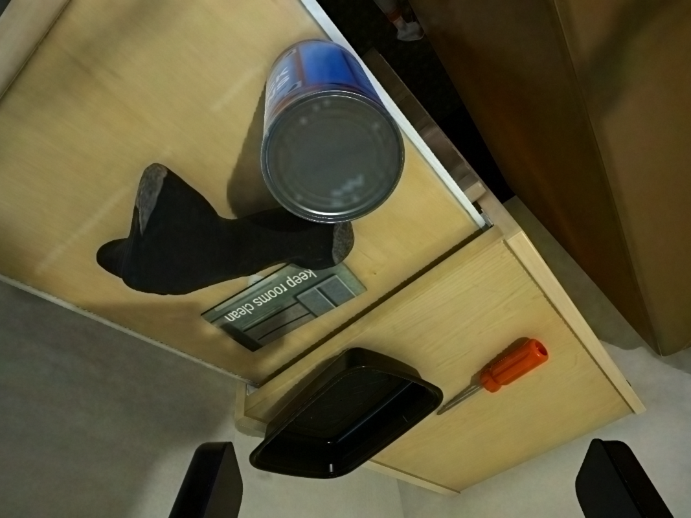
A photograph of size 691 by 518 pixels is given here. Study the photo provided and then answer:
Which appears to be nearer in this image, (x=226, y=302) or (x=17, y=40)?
(x=17, y=40)

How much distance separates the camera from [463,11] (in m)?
0.474

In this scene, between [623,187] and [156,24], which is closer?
[156,24]

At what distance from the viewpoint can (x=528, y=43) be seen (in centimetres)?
34.9

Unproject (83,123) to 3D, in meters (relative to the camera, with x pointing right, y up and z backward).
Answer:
(-0.181, 0.094, -0.290)

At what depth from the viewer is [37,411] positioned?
0.418 m

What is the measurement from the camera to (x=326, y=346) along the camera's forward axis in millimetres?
448

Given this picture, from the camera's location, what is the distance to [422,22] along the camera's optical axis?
766 mm

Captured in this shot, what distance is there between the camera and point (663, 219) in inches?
16.67

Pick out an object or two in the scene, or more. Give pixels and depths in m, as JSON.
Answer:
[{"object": "black container", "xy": [333, 439], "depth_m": 0.548}, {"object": "can", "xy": [342, 140], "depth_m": 0.205}, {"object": "black sock", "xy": [162, 239], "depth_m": 0.284}, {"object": "small booklet", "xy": [302, 289], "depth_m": 0.412}, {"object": "screwdriver", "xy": [502, 371], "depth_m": 0.469}]

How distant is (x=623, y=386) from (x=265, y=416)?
0.530 metres

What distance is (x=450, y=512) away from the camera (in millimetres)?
768

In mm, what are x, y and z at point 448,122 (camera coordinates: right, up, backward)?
(282, 371, -1065)

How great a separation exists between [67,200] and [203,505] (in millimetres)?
321

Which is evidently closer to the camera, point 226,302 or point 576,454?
point 226,302

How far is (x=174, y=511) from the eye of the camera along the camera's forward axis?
3.20 inches

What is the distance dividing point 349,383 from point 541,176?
1.500 feet

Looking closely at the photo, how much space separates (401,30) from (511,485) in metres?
0.950
